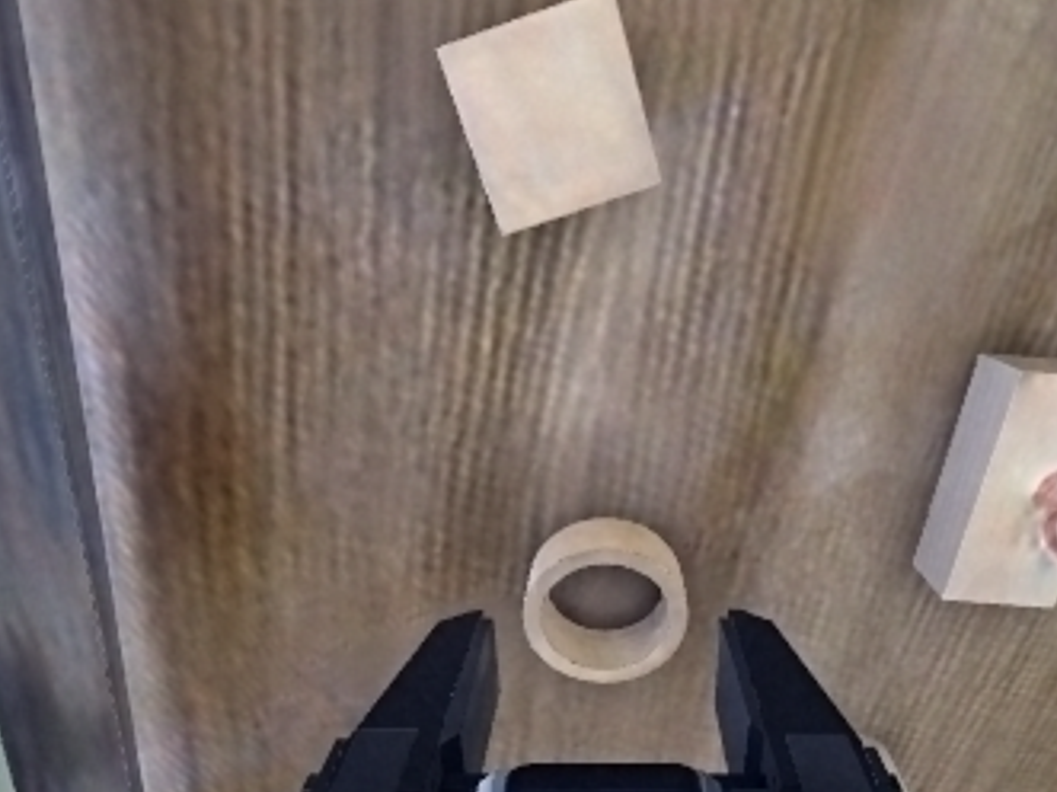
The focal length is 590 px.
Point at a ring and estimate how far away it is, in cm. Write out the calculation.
Position in the image: (573, 649)
Edge pixels: (605, 518), (605, 683)
Apparent size = 683 - 518 = 165 px
Physical size ≈ 4.4 cm
Depth = focal length × physical size / apparent size = 590 × 4.4 / 165 = 15.7 cm
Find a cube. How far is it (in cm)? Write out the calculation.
Position in the image: (547, 81)
Edge pixels: (468, 140), (638, 83)
Apparent size = √((638 - 468)² + (140 - 83)²) = 179 px
Physical size ≈ 2.9 cm
Depth = focal length × physical size / apparent size = 590 × 2.9 / 179 = 9.6 cm
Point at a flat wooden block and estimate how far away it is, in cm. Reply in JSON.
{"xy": [1029, 525], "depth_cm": 13.9}
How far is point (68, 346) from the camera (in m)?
0.138
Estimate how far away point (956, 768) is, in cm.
18.8
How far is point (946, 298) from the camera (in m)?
0.136
